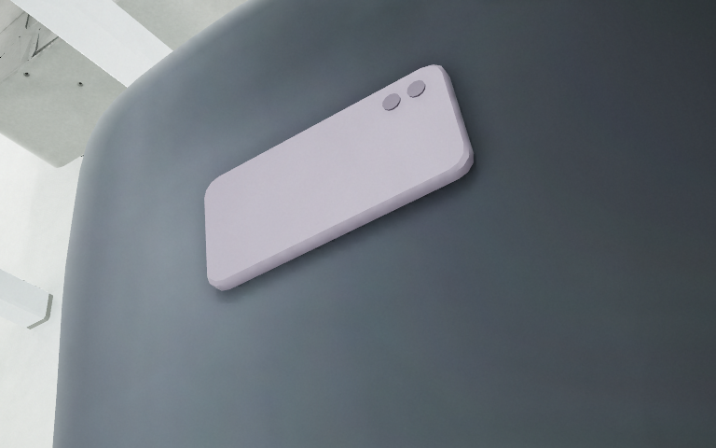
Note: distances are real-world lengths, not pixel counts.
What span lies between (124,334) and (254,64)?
178 mm

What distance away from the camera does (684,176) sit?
329 mm

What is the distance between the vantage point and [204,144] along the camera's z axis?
50.1 centimetres

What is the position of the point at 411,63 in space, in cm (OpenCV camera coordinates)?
(2.8, -8.3, 44.3)

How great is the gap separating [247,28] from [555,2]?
0.687ft

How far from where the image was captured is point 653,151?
34.2 cm

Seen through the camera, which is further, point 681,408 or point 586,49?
point 586,49

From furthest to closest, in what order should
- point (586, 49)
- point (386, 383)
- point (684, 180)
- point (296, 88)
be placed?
point (296, 88), point (586, 49), point (386, 383), point (684, 180)

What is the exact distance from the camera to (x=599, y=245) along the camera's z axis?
333 mm

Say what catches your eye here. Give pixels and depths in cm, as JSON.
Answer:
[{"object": "phone", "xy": [323, 160], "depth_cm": 42.7}]

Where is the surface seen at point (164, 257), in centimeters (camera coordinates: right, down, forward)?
(-10.6, 1.8, 46.8)

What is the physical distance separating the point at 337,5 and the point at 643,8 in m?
0.188

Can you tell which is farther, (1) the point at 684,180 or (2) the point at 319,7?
(2) the point at 319,7

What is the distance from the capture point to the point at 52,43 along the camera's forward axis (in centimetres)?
125.6

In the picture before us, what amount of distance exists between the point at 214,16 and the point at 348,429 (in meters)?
0.987

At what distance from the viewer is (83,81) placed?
1.312 m

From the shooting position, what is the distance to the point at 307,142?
1.444ft

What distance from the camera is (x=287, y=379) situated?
0.380 metres
